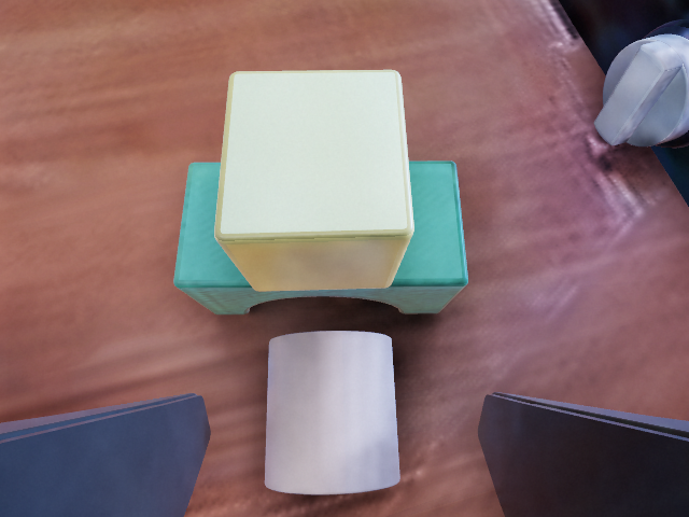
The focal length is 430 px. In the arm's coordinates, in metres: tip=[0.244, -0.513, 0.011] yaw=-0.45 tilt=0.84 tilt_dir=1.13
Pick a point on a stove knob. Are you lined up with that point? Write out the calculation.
Stove knob: pixel (633, 87)
Spot straight below the gripper: (344, 411)
Gap right in the image ≈ 0.079 m
Gap up in the image ≈ 0.083 m
Image right, in the arm's axes = (cos(yaw), sin(yaw)) = (cos(-0.45), sin(-0.45)) = (0.900, -0.435)
Image up, in the arm's axes = (-sin(yaw), cos(yaw)) = (0.435, 0.900)
Move = gap right × image right + gap up × image up = 0.079 × (0.900, -0.435) + 0.083 × (0.435, 0.900) = (0.107, 0.040) m
Target = tip + move = (0.244, -0.513) + (0.107, 0.040) = (0.351, -0.473) m
Distance to move = √(0.107² + 0.040²) = 0.114 m
Lined up (within 0.02 m)? 0.114 ≥ 0.02, so no
